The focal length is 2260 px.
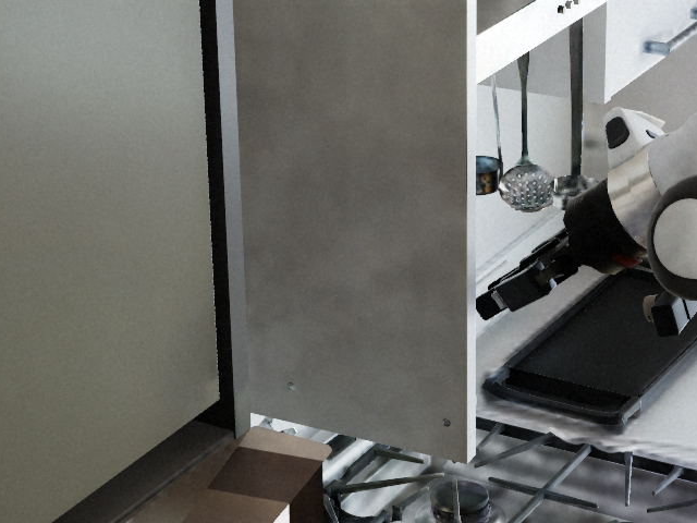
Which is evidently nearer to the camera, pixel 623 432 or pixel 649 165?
pixel 649 165

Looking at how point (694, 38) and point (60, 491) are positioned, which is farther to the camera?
point (694, 38)

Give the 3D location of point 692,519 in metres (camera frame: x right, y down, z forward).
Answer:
(0.446, 0.335, 2.926)

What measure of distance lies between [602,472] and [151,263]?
6.067 ft

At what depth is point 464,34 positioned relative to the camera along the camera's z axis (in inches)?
73.24

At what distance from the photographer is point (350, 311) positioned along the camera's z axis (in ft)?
6.63

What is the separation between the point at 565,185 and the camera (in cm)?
286.7

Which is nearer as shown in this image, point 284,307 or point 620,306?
point 284,307

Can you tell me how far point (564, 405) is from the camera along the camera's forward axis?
3.15 metres

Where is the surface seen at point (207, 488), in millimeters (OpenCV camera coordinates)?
(-78, 125, 1244)

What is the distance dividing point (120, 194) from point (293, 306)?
0.88 m

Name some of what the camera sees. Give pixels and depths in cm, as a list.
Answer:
- hanging slotted spoon [525,159]: 289.1 cm
- hanging ladle [570,183]: 286.7 cm

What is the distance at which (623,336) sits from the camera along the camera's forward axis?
334.6 centimetres

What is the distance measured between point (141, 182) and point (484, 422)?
192.0cm

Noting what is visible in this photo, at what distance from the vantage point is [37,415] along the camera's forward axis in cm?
115.3

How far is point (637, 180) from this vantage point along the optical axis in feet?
6.18

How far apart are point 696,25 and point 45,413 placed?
1.99m

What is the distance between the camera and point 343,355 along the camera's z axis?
2.04 metres
